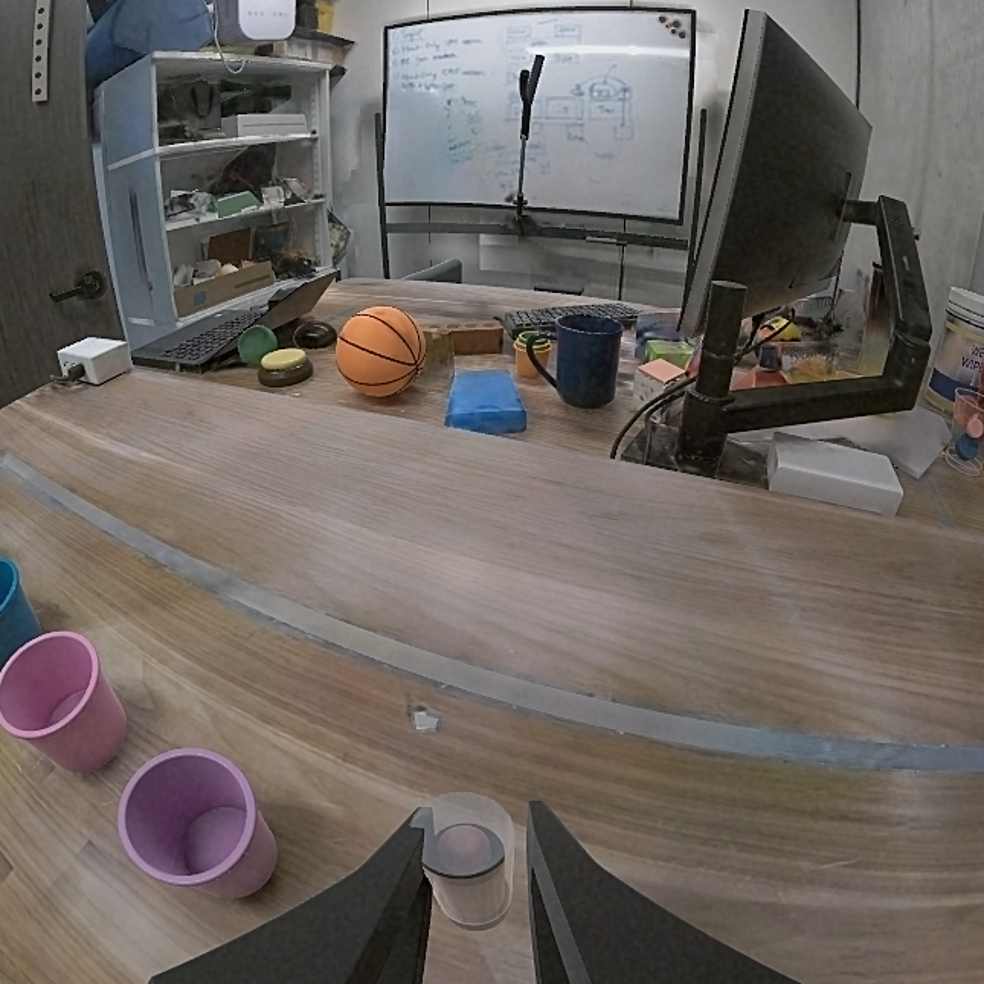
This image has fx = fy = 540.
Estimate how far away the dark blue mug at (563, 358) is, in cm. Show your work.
Actual span: about 11.5 cm
Edges: (528, 354), (619, 365)
Span in the image = sqrt((619 - 528)^2 + (365 - 354)^2) = 92 px
Distance from the camera = focal length * actual span / span in the image = 540 * 11.5 / 92 = 67.5 cm
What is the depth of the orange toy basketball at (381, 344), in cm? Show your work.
Actual span: about 11.2 cm
Edges: (381, 307), (381, 396)
Span in the image = 396 - 307 = 89 px
Distance from the camera = focal length * actual span / span in the image = 540 * 11.2 / 89 = 68.0 cm
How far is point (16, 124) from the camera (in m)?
0.874
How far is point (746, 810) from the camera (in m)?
0.198
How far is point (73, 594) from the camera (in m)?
0.307
